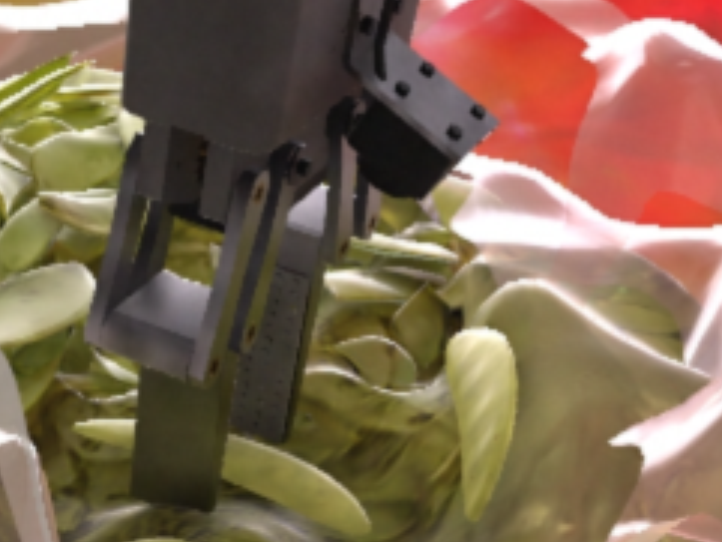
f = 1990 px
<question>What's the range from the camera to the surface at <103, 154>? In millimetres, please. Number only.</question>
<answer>666</answer>
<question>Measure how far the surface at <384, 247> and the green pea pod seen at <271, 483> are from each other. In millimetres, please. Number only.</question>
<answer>129</answer>
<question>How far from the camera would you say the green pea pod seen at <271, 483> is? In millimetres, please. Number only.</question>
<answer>533</answer>
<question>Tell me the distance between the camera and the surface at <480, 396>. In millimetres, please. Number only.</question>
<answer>547</answer>
